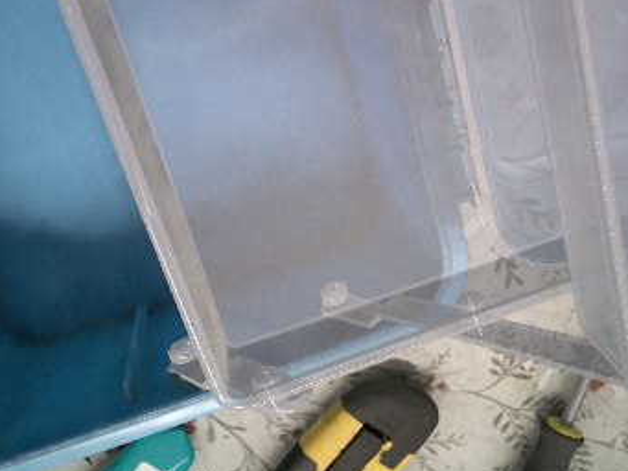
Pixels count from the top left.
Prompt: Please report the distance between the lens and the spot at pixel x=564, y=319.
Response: Roughly 288 mm

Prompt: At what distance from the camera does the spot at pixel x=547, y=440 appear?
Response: Roughly 288 mm

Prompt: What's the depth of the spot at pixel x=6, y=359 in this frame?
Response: Roughly 237 mm

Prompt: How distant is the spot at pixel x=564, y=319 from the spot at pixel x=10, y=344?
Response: Roughly 213 mm

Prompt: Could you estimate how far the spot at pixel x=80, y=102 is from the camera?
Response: Roughly 230 mm

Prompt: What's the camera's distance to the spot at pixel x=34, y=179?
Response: Roughly 236 mm

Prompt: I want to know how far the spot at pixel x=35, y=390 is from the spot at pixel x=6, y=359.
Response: Roughly 21 mm

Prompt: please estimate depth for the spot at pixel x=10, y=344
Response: Roughly 244 mm

